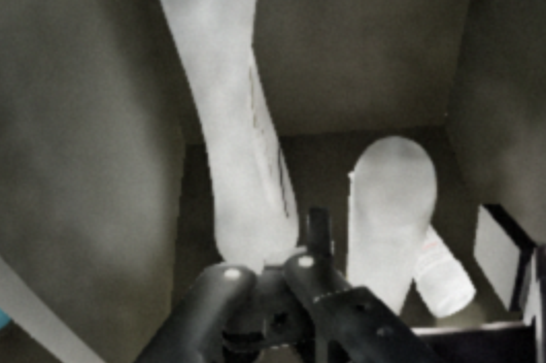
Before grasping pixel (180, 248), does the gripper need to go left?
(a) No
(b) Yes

(b)

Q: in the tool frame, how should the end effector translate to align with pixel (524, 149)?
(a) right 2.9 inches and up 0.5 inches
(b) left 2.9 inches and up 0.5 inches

(a)

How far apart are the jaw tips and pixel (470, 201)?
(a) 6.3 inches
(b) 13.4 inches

(a)

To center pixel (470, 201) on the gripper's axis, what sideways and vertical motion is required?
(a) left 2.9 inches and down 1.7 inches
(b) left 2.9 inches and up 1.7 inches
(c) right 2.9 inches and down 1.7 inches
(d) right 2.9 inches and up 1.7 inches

(c)

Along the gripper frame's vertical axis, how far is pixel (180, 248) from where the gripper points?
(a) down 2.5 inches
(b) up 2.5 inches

(a)

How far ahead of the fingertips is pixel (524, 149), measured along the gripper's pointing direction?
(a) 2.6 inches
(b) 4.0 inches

(a)

